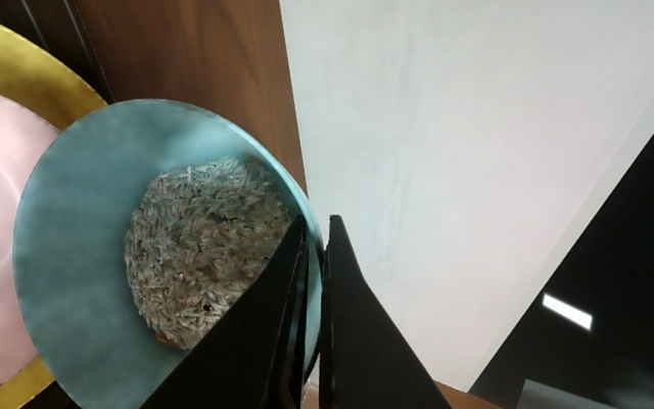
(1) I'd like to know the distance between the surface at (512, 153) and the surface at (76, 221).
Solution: Around 36.7 cm
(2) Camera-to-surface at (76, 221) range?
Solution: Around 12.3 cm
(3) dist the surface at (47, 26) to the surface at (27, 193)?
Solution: Around 9.4 cm
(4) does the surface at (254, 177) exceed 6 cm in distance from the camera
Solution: Yes
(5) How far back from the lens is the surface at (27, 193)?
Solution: Around 10.4 cm
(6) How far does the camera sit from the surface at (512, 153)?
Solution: Around 31.6 cm
